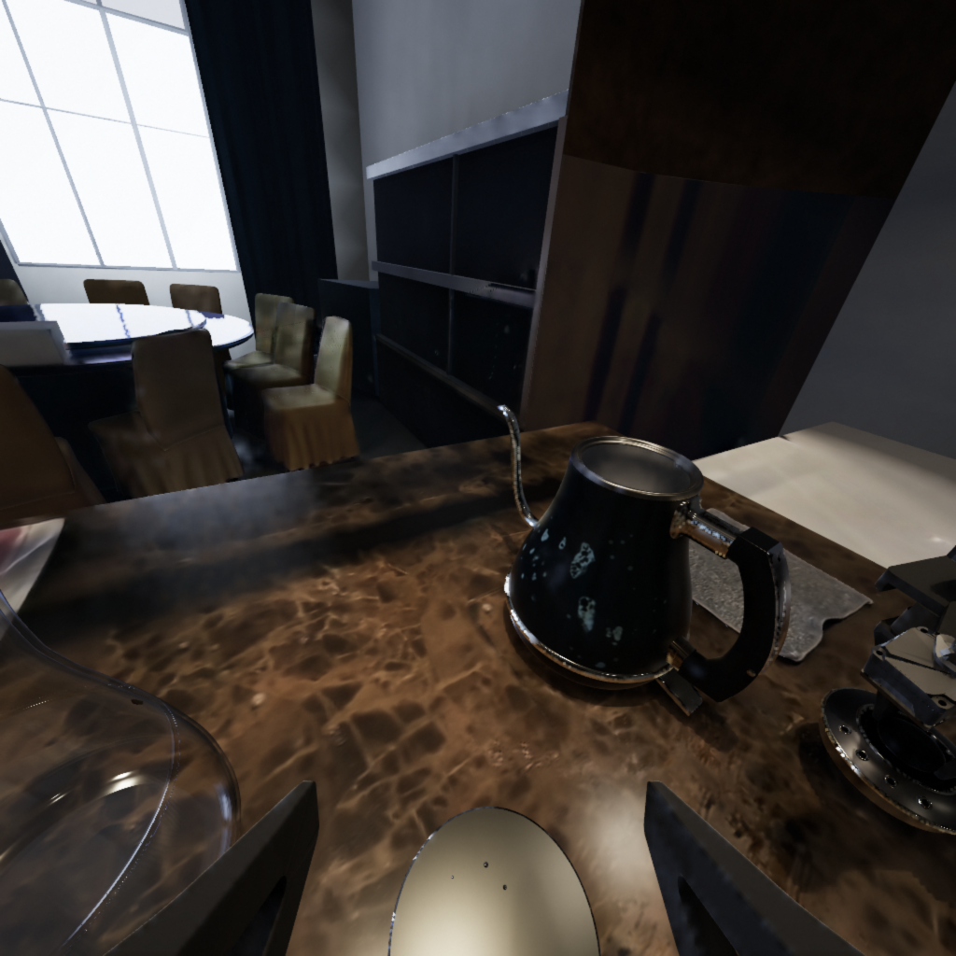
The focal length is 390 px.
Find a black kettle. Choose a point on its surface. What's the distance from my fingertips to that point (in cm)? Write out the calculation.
Where the fingertips would meet: pixel (481, 803), depth ≈ 8.9 cm
Black kettle: pixel (618, 611), depth ≈ 26.8 cm
Forward = object depth − fingertip depth = 26.8 − 8.9 = 17.9 cm
Right of the fingertips ≈ 9.7 cm
Down from the fingertips ≈ 1.8 cm
Total distance = √(forward² + right² + down²) = √(17.9² + 9.7² + 1.8²) = 20.4 cm
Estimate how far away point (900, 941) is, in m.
0.20
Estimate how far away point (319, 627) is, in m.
0.34
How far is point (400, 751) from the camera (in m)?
0.26
